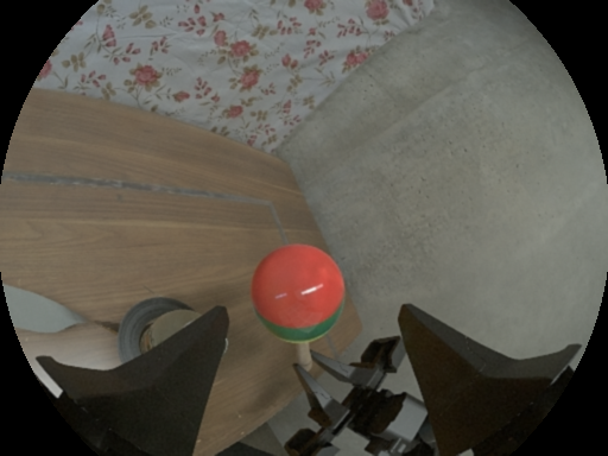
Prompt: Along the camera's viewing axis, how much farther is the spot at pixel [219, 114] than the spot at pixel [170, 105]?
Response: My estimate is 4.8 in.

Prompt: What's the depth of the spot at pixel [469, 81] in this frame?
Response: It's 18.2 in away.

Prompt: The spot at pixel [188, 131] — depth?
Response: Around 19.1 in.

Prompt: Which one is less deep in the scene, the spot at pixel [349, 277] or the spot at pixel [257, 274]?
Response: The spot at pixel [257, 274] is the nearer one.

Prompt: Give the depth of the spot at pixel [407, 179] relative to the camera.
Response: The camera is 24.3 in from the spot at pixel [407, 179].

